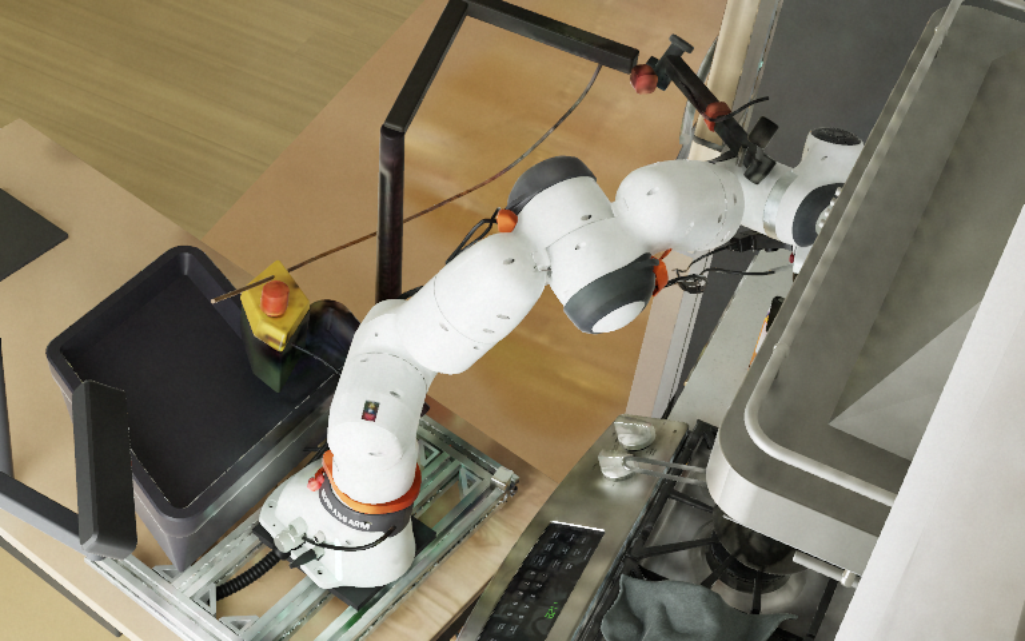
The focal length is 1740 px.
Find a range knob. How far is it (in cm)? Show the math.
Pixel: (625, 428)
Endpoints: (616, 433), (655, 433)
Apparent size = 655 − 616 = 39 px
Physical size ≈ 5.6 cm
Depth = focal length × physical size ÷ apparent size = 1740 × 5.6 ÷ 39 = 249.8 cm
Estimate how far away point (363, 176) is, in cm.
416.7
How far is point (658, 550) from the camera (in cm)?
227.5
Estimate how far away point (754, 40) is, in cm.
290.7
